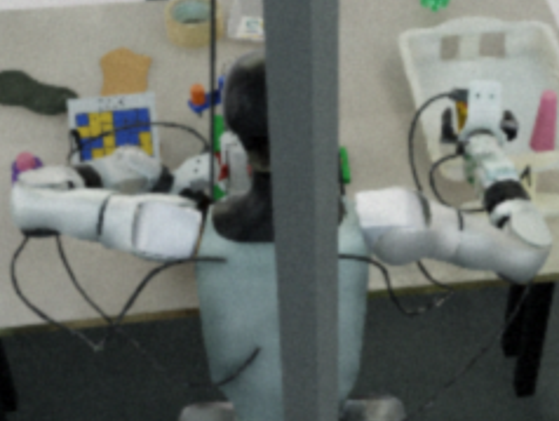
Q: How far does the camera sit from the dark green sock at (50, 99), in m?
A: 1.97
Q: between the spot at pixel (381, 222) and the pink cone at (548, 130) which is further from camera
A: pink cone at (548, 130)
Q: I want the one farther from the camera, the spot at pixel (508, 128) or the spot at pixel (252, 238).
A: spot at pixel (508, 128)
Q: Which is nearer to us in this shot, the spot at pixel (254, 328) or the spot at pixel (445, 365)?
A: spot at pixel (254, 328)
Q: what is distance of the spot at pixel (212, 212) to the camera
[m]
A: 1.32
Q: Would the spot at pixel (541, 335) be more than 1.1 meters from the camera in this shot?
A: Yep
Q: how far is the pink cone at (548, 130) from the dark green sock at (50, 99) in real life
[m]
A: 0.85
